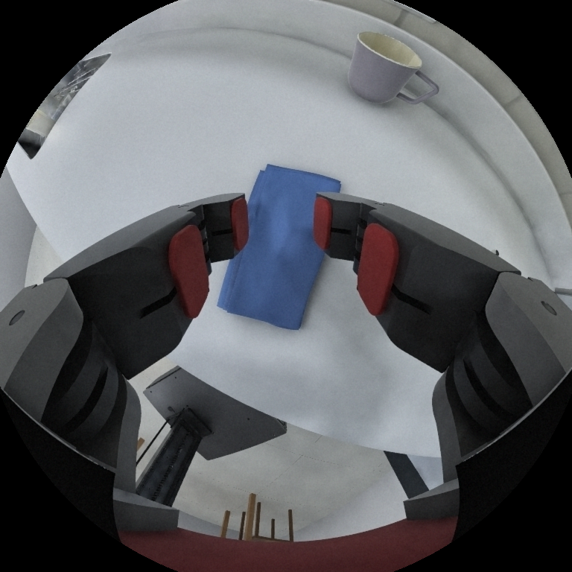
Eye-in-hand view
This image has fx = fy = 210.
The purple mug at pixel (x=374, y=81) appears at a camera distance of 16.6 centimetres.
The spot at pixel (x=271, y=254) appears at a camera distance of 22.0 centimetres.
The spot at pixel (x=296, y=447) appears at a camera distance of 123.7 centimetres.
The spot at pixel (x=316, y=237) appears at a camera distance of 14.9 centimetres.
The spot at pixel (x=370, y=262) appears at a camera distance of 8.0 centimetres.
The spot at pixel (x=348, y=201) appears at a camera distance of 11.2 centimetres.
